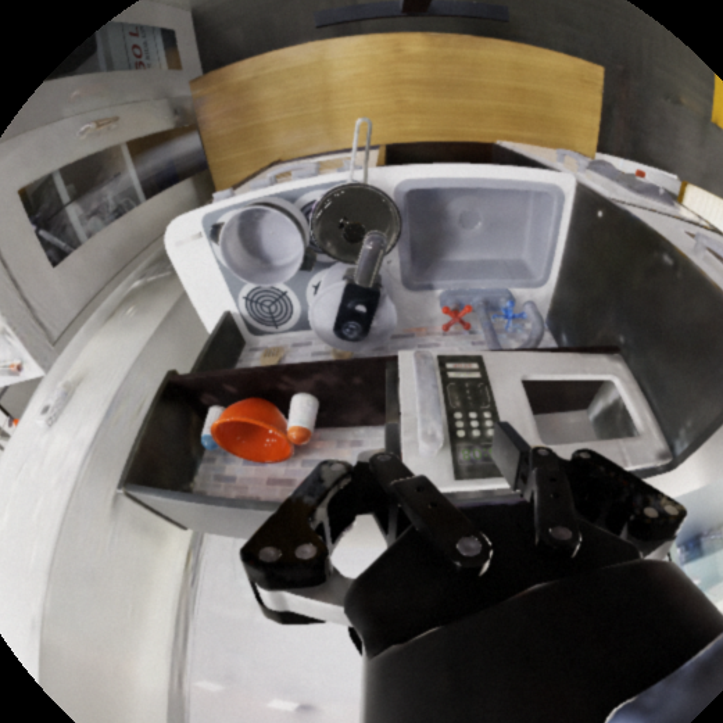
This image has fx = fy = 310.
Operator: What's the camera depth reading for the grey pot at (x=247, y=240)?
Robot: approximately 44.7 centimeters
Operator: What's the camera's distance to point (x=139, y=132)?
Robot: approximately 56.3 centimeters
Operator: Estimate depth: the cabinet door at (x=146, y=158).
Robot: approximately 62.2 centimeters
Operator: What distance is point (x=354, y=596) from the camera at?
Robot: approximately 5.6 centimeters
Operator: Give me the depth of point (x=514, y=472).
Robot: approximately 12.3 centimeters
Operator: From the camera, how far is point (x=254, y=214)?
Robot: approximately 41.5 centimeters
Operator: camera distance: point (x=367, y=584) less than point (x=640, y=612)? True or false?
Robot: false
